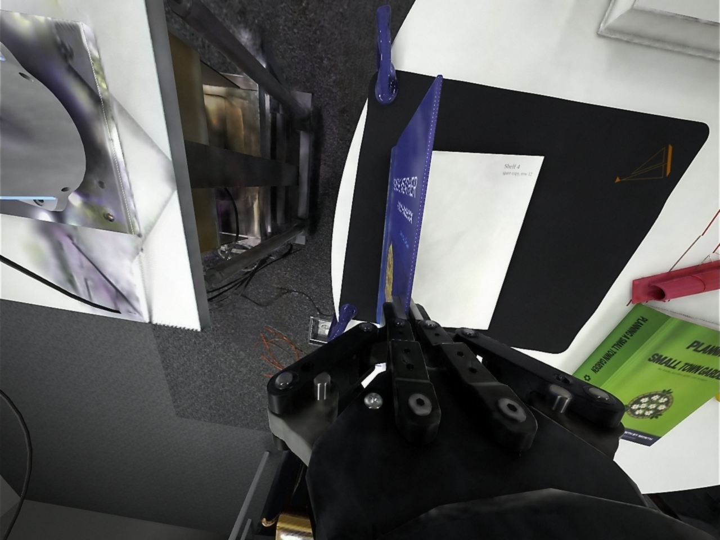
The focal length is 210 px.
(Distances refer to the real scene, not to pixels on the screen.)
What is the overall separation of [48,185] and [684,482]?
1.35m

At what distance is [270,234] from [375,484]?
1.00 metres

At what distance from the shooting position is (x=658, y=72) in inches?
9.85

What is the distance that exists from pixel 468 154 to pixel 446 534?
312mm

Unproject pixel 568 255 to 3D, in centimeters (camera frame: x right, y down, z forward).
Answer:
(32.5, -2.2, 33.3)

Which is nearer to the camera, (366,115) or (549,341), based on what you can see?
(366,115)

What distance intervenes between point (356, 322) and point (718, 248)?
560 mm

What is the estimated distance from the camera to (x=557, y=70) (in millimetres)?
256

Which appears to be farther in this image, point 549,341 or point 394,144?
point 549,341

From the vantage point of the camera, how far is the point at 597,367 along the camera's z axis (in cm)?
38.2

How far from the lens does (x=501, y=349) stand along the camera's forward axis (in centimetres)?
9.8

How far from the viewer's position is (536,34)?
0.24m

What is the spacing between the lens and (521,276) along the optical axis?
0.35 m

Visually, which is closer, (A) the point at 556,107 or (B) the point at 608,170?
(A) the point at 556,107

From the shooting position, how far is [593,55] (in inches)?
9.79

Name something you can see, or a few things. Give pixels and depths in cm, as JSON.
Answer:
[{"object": "open book", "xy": [429, 242], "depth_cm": 29.8}, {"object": "blue clamp", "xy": [386, 73], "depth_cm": 24.9}]

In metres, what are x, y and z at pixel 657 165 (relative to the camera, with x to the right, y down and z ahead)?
(0.393, -0.138, 0.282)

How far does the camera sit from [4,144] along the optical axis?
0.22 metres
